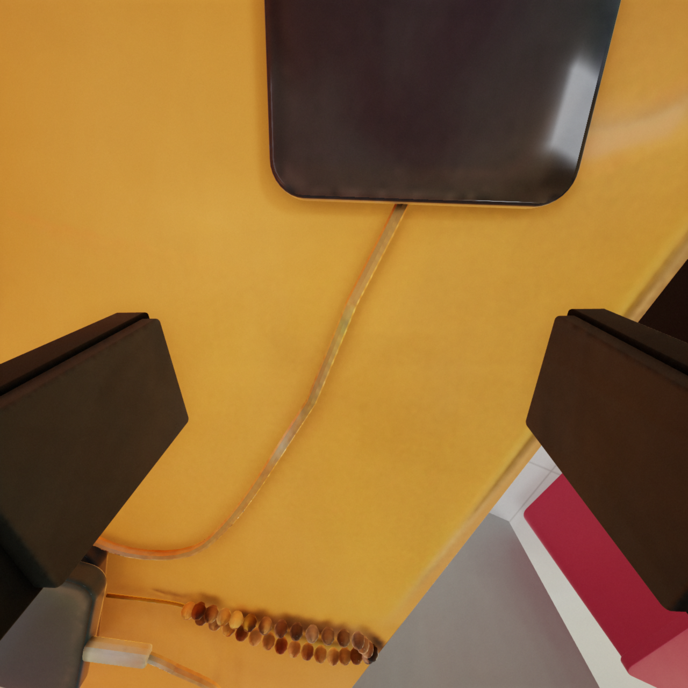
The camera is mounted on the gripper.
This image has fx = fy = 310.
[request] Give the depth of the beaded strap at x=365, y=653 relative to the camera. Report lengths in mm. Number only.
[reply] 146
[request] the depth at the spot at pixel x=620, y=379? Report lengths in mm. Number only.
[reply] 45
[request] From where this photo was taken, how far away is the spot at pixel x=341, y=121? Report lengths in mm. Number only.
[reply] 75
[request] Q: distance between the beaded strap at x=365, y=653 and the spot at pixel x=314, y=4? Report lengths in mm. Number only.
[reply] 238
